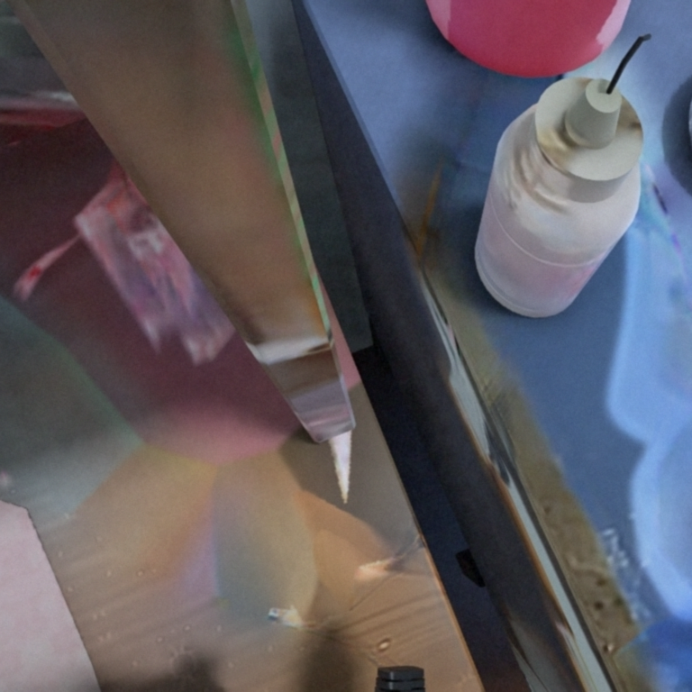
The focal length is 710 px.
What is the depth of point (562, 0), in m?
0.25
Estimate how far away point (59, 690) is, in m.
0.26
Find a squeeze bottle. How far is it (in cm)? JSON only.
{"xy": [568, 147], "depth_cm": 17.3}
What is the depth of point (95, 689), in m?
0.26
